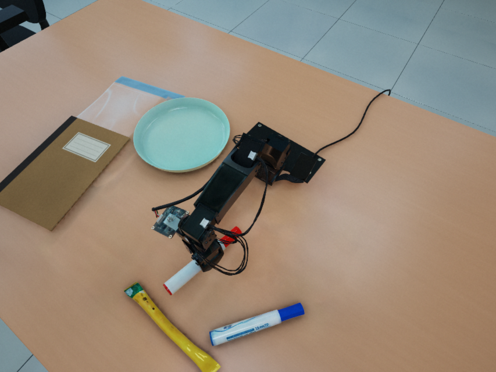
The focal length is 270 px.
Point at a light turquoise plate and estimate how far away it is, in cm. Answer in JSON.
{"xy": [178, 145], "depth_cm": 52.3}
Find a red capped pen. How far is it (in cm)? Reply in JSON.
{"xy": [192, 269], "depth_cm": 36.2}
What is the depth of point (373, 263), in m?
0.407
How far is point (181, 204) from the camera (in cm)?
46.1
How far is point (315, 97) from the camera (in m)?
0.593
